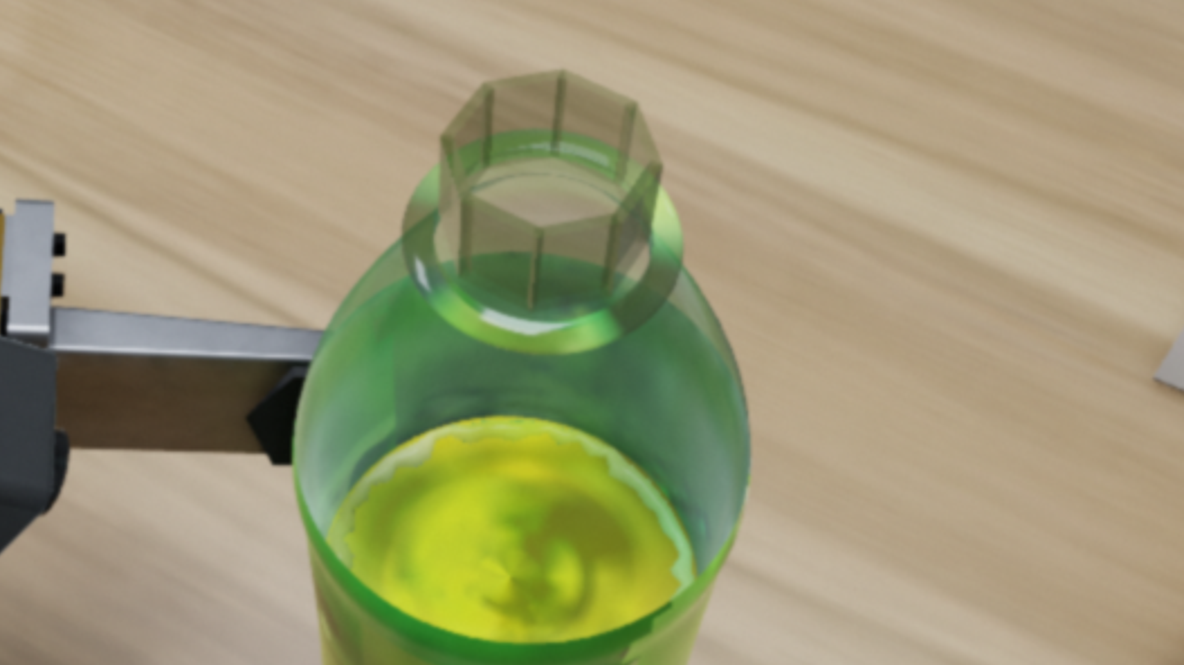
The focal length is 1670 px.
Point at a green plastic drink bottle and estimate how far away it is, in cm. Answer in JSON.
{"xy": [497, 344], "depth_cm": 18.3}
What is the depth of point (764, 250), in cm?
47.2
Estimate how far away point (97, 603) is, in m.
0.41
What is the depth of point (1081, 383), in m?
0.45
